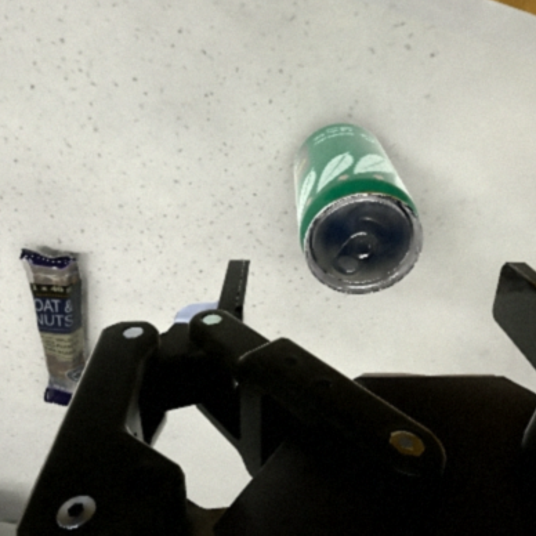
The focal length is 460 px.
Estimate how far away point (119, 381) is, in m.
0.09
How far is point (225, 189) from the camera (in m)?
0.31
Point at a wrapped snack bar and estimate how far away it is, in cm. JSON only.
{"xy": [60, 315], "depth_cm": 34.4}
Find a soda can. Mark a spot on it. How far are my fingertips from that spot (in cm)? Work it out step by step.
Where the fingertips would meet: at (366, 271), depth ≈ 17.2 cm
Soda can: at (361, 236), depth ≈ 20.8 cm
Forward = object depth − fingertip depth = 20.8 − 17.2 = 3.6 cm
Right of the fingertips ≈ 0.5 cm
Down from the fingertips ≈ -1.5 cm
Total distance = √(forward² + right² + down²) = √(3.6² + 0.5² + (-1.5)²) = 3.9 cm
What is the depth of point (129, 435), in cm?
7.9
